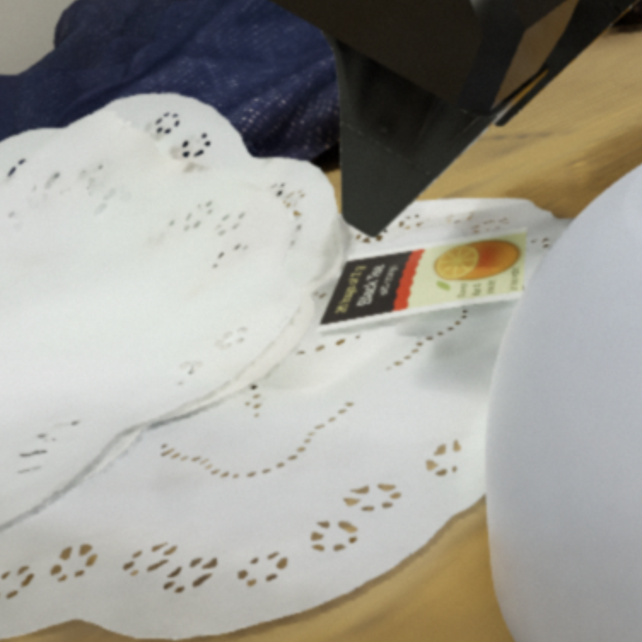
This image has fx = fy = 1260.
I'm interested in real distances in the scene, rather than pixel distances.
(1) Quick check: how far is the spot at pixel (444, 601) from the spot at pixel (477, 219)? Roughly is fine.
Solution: 21 cm.
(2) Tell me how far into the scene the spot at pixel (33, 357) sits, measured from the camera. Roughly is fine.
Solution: 41 cm.
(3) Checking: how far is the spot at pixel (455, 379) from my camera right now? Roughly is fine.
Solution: 33 cm.
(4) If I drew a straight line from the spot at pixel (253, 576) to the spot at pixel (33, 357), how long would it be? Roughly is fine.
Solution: 17 cm.
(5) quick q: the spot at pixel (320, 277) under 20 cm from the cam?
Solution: No.
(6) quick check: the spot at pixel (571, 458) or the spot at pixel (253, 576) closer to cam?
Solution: The spot at pixel (571, 458).
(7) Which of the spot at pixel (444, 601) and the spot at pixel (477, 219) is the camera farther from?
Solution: The spot at pixel (477, 219).
